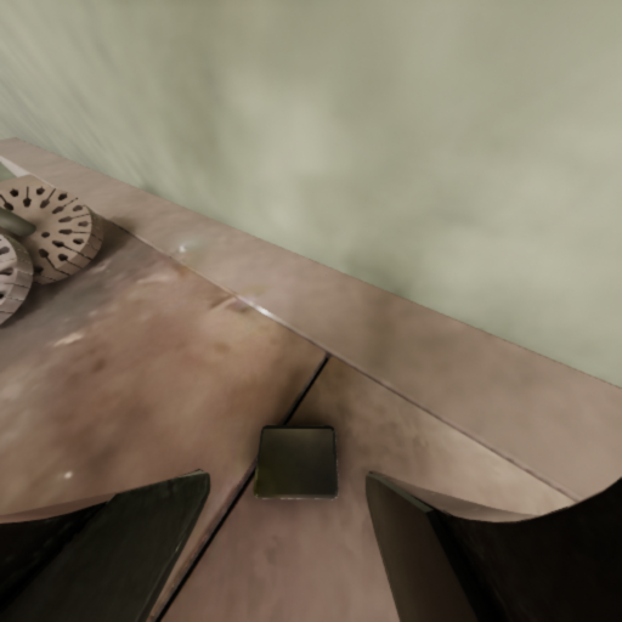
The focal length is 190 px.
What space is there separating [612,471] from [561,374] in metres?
0.060

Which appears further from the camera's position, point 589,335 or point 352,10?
point 589,335

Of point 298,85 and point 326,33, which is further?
point 298,85

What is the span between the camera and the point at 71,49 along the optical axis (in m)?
0.223

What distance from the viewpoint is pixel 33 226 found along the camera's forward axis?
0.220 metres

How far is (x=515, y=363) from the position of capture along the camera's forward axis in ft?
0.499

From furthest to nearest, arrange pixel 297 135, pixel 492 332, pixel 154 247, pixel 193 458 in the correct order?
pixel 154 247 > pixel 492 332 > pixel 297 135 > pixel 193 458

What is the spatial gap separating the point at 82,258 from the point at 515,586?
1.259ft

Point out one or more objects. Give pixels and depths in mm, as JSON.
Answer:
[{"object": "small dark block", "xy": [295, 469], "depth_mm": 103}]

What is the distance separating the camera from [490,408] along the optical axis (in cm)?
13.4

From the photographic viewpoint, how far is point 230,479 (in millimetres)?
116

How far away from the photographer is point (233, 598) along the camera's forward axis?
3.55 inches

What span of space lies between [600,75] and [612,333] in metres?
0.145

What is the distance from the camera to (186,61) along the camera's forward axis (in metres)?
0.157

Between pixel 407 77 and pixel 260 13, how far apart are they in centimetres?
10.0

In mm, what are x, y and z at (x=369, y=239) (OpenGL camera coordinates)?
(55, 66, -175)

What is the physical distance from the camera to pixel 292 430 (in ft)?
0.374

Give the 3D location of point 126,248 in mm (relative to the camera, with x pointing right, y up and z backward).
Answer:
(-258, 88, -262)
